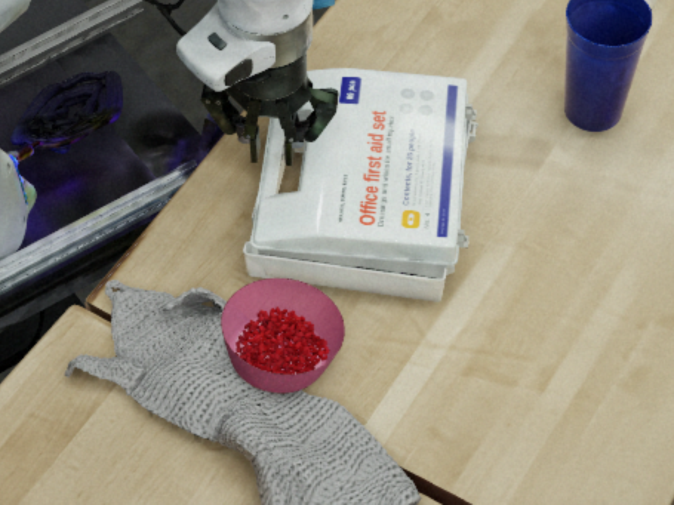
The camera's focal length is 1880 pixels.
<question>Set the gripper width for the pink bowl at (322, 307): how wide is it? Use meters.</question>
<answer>0.12 metres</answer>
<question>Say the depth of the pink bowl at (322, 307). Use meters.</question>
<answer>1.84 metres</answer>
